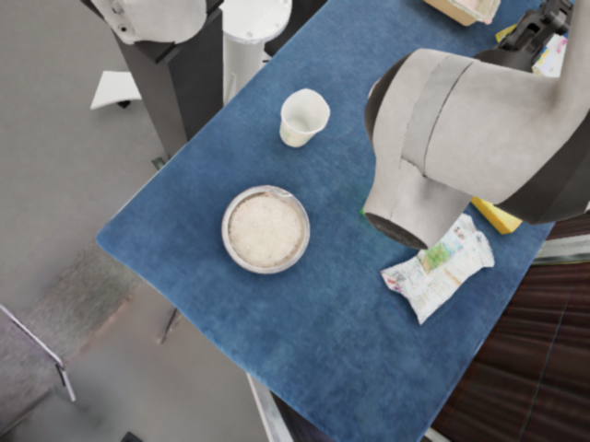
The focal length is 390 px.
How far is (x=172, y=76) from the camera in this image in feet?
2.310

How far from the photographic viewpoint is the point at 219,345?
1.946ft

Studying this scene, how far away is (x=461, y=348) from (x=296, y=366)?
28.3 centimetres

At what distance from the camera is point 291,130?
585mm

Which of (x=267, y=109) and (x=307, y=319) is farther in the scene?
(x=267, y=109)

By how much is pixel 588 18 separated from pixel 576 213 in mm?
127

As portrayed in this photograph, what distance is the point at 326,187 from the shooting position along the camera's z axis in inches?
26.17

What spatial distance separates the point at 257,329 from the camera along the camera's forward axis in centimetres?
60.6

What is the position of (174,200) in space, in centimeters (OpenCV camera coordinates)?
(-19.0, -3.3, 61.7)

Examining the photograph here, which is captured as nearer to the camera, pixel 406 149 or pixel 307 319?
pixel 406 149

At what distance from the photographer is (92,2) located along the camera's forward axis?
0.633 meters

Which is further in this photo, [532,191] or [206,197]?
[206,197]

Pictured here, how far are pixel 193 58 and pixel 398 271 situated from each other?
0.528 m

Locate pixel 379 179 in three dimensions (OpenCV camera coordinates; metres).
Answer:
(0.075, -0.037, 0.347)

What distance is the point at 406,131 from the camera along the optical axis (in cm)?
29.6

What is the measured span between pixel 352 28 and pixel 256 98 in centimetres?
23.3

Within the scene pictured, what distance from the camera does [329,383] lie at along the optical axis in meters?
0.611
